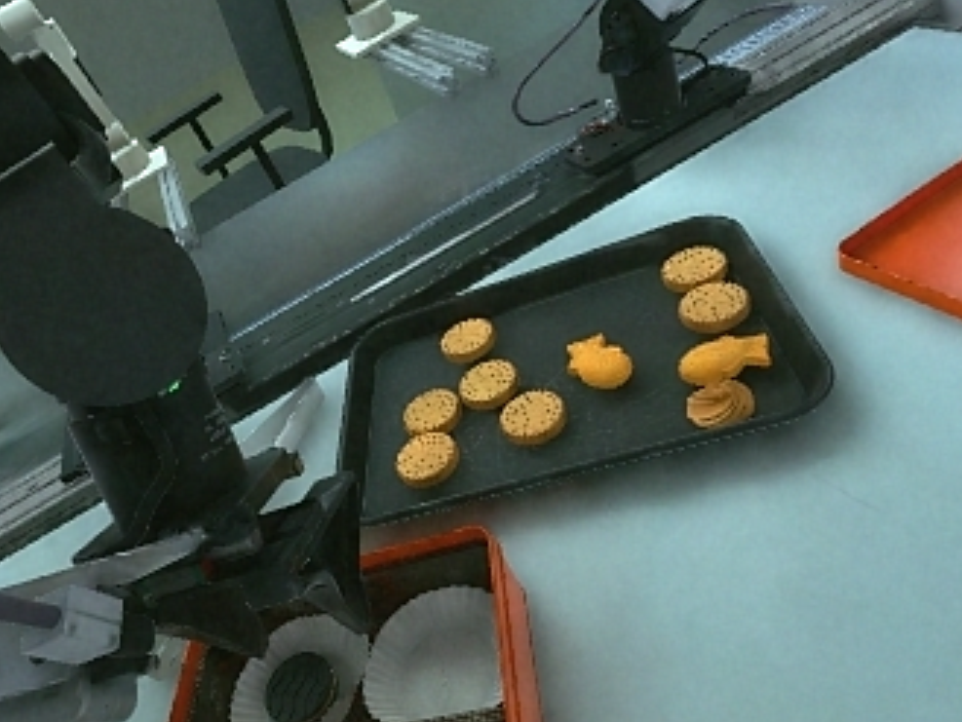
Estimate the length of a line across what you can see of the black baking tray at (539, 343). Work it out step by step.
Physical span ≈ 34.7 cm
Edges: (342, 421), (797, 306)
Span in pixels = √((797 - 342)² + (421 - 306)²) = 469 px
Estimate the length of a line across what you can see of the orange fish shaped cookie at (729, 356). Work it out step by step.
Physical span ≈ 6.0 cm
Edges: (681, 373), (768, 344)
Span in pixels = √((768 - 681)² + (373 - 344)²) = 92 px
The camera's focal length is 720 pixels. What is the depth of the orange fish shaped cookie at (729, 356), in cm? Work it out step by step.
Distance from the camera = focal length × physical span / span in pixels = 720 × 6.0 / 92 = 47.0 cm
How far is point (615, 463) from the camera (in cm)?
45.6
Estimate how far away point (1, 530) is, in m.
0.743
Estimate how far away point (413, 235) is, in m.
0.841
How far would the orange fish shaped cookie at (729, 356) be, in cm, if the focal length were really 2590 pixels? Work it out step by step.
Distance from the camera = focal length × physical span / span in pixels = 2590 × 6.0 / 92 = 168.9 cm
